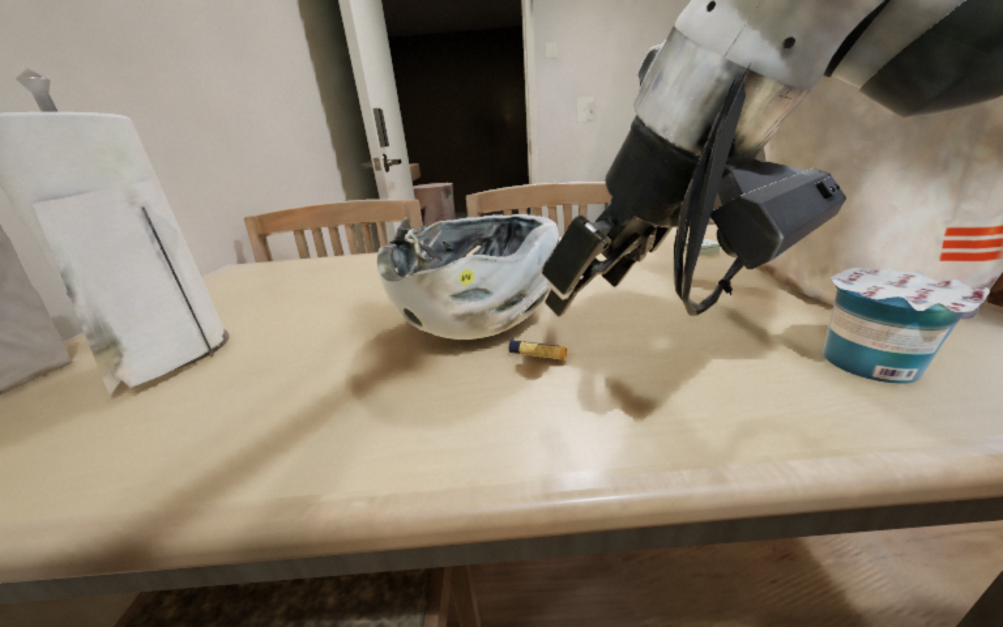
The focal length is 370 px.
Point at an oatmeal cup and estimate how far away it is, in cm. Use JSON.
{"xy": [879, 324], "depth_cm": 32.6}
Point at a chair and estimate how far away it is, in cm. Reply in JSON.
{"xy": [259, 230], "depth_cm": 100.3}
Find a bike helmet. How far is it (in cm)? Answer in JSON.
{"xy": [509, 277], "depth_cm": 39.5}
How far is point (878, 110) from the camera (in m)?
0.389
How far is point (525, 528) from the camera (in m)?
0.256
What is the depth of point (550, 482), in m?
0.270
